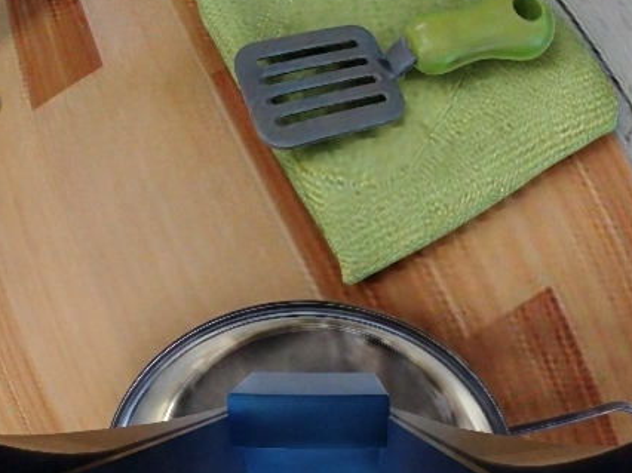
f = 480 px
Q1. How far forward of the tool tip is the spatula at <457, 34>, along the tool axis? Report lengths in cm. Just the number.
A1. 5.8

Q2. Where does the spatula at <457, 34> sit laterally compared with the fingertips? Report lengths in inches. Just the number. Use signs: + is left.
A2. -1.5

